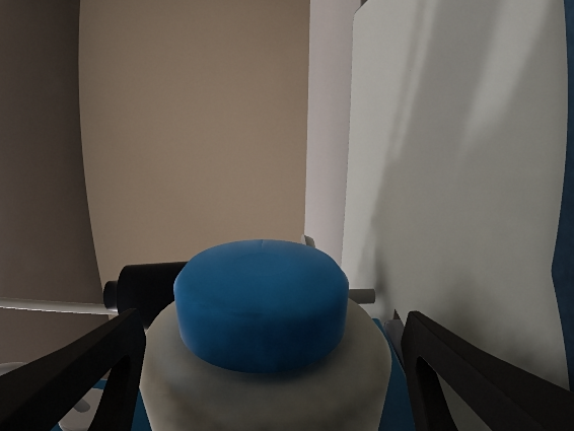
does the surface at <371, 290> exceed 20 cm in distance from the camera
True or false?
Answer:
True.
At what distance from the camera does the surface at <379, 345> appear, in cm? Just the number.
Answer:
13
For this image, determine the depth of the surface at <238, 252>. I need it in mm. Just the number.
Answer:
142
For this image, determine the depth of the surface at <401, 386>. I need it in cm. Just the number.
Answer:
17
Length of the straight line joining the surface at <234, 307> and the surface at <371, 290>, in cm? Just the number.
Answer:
20
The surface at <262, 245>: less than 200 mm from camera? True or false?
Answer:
True.
